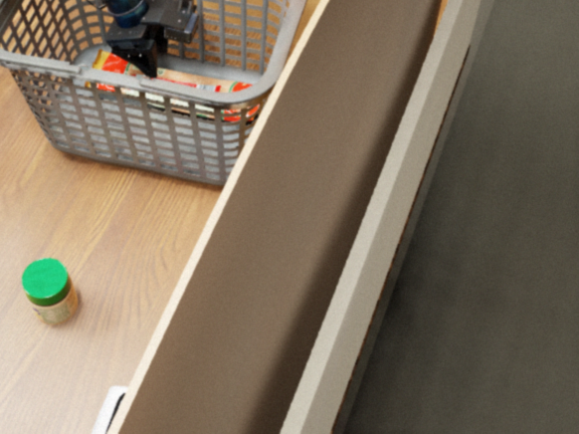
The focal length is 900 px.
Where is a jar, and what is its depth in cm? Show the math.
Location: (70, 301)
Endpoints: (34, 313), (76, 295)
Size in pixels = √((76 - 34)² + (313 - 295)²) = 46 px
Actual size ≈ 6.4 cm
Depth = focal length · actual size / size in pixels = 900 · 6.4 / 46 = 125.2 cm
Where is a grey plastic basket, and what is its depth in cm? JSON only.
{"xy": [86, 114], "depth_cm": 132.3}
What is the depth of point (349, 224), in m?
1.013
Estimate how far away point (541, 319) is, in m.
2.066
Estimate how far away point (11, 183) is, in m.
1.457
